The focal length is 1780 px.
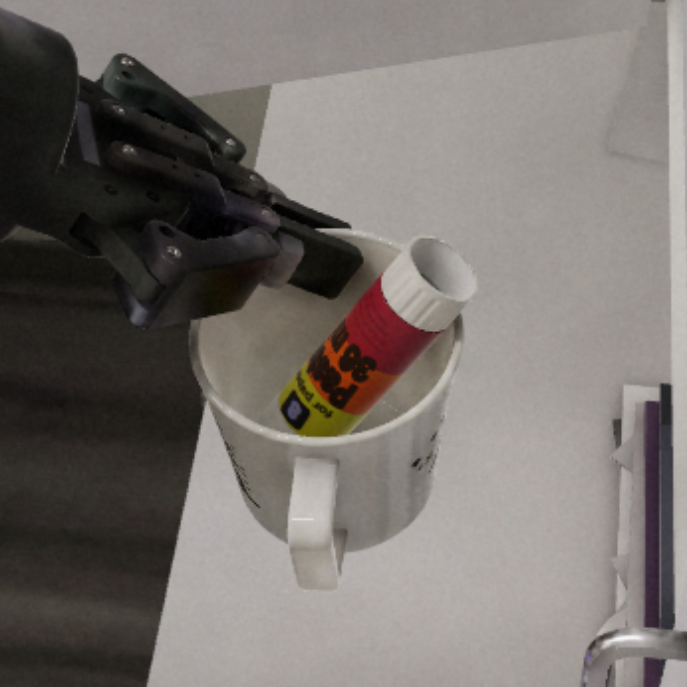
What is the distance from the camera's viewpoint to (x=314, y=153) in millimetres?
1537

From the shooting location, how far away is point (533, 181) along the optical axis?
4.961ft

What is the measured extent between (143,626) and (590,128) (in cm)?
98.2

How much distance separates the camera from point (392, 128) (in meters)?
1.56

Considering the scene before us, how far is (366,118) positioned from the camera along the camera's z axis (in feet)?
5.14

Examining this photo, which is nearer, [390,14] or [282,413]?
[282,413]

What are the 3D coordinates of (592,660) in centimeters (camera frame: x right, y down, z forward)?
(6.7, 8.5, 48.2)

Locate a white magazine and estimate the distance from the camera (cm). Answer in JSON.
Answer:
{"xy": [622, 453], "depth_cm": 130.9}

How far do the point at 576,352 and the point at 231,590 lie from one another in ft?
1.10

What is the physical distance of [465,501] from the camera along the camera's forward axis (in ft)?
4.27

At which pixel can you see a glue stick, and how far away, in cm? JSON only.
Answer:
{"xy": [326, 396], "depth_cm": 62.8}

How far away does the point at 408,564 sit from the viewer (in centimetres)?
126.9

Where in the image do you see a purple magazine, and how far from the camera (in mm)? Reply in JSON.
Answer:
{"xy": [652, 499], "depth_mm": 1263}

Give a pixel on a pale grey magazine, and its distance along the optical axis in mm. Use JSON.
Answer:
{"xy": [638, 539], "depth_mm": 1255}

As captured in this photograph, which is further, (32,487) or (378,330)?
(32,487)

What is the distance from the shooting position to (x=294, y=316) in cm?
66.7

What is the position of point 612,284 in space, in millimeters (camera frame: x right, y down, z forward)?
(217, -47, 1436)

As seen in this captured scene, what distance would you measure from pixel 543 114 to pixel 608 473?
38.9cm

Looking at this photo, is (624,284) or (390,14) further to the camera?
(624,284)

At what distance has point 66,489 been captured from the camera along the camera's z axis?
2365mm

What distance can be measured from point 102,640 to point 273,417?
5.345 ft
